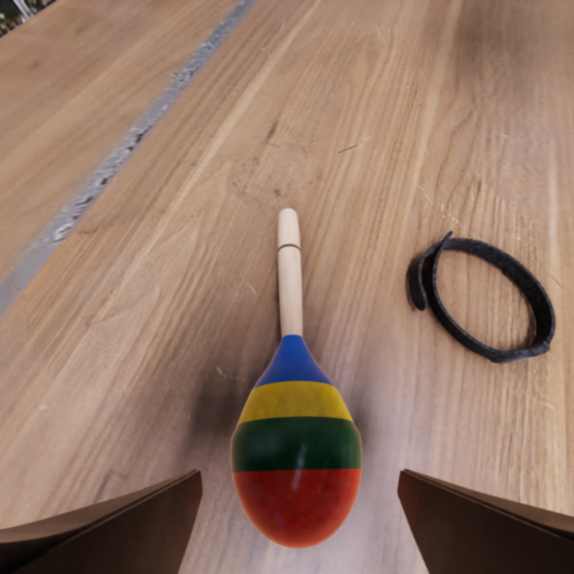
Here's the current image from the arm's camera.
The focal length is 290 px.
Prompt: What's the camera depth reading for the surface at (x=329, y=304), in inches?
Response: ~7.5 in

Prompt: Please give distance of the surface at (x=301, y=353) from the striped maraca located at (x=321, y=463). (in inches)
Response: ~2.0 in

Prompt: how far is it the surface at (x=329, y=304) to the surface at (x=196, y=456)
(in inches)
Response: ~4.6 in

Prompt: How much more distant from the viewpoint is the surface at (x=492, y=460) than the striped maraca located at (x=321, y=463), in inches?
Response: ~1.9 in

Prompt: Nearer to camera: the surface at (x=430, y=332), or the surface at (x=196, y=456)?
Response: the surface at (x=196, y=456)

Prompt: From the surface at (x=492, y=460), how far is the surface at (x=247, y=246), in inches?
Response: ~7.7 in

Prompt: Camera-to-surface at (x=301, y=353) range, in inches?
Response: ~5.7 in

